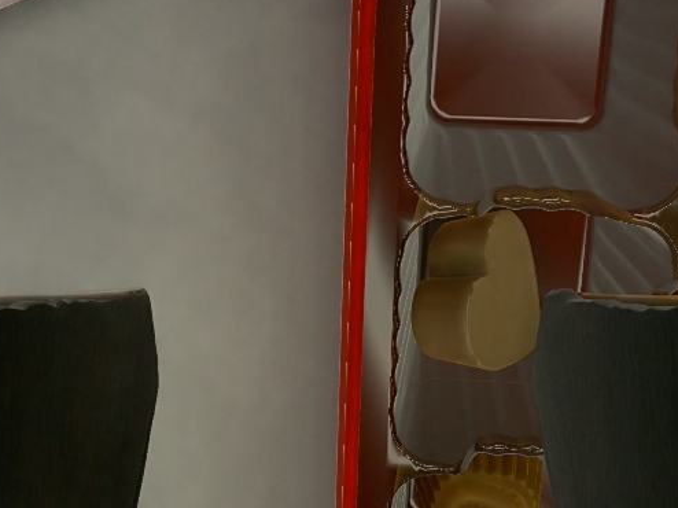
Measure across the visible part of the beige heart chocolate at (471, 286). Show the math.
Actual size: about 2.8 cm
Edges: (462, 220), (483, 369)
Apparent size = sqrt((483 - 462)^2 + (369 - 220)^2) = 150 px
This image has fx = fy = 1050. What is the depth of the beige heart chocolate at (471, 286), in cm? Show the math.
Distance from the camera = focal length * actual size / apparent size = 1050 * 2.8 / 150 = 19.6 cm
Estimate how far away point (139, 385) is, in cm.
9.6
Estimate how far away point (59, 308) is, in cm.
6.9
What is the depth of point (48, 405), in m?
0.067
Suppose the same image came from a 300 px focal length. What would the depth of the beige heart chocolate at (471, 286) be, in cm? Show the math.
Distance from the camera = focal length * actual size / apparent size = 300 * 2.8 / 150 = 5.6 cm
